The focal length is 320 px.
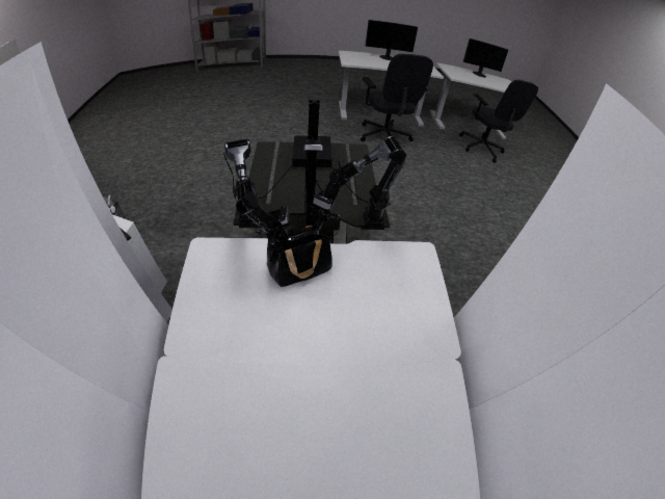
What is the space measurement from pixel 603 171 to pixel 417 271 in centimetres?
95.0

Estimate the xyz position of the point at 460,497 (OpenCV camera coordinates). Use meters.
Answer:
(0.448, 0.865, 0.800)

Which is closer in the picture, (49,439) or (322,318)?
(49,439)

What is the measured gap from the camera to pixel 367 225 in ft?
4.985

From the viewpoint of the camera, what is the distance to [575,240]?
24.74 inches

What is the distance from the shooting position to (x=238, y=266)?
1344 mm

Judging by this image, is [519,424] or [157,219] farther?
[157,219]

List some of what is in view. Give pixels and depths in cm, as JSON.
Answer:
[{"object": "black bag", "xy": [311, 257], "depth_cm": 127.9}]

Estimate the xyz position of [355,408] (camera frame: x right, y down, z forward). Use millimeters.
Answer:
(82, 555, 1011)

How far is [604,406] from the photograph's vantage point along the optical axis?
45.2cm

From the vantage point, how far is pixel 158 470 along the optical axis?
2.576ft

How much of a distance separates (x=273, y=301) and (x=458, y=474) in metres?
0.981

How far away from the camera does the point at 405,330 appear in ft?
3.984

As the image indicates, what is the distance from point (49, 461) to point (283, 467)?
71.4cm

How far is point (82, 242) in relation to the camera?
2.128ft

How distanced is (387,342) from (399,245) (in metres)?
0.500

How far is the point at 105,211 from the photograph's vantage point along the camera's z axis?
3.795 feet

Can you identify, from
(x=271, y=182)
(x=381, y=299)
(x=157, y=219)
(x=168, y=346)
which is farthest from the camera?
(x=271, y=182)
